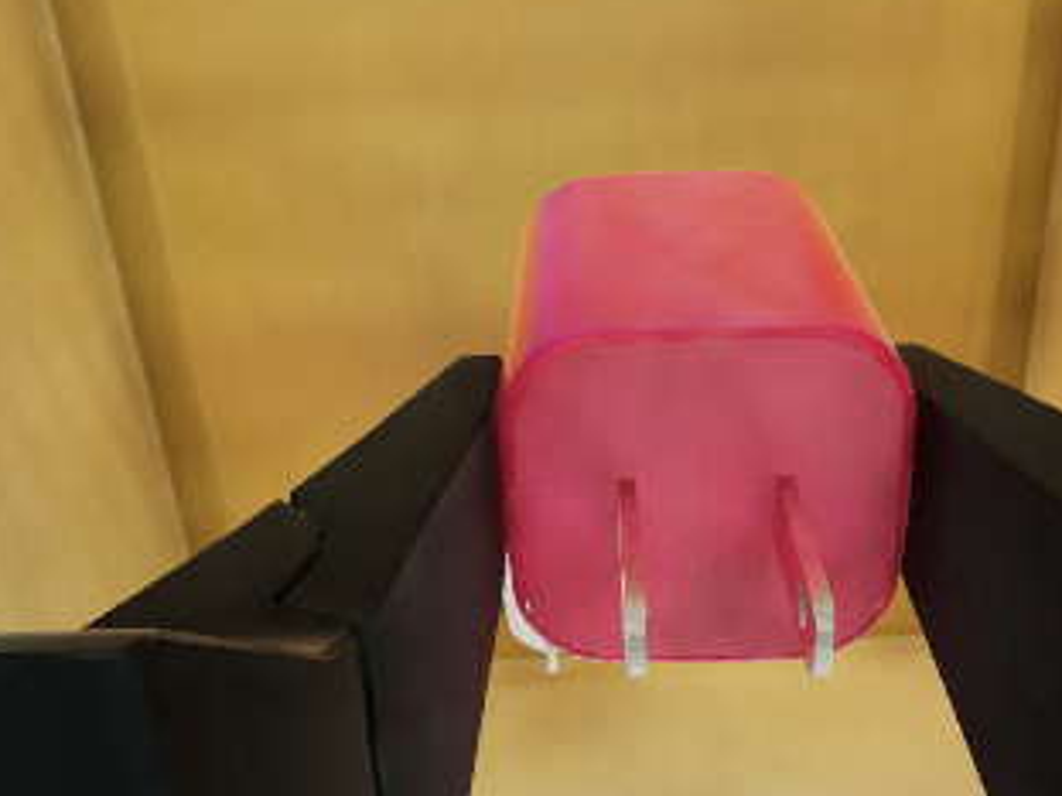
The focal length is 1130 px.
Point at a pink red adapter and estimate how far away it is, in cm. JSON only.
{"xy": [671, 360], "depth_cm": 8.6}
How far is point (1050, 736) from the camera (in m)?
0.074
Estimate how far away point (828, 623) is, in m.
0.076
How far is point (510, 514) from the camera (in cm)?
9.3
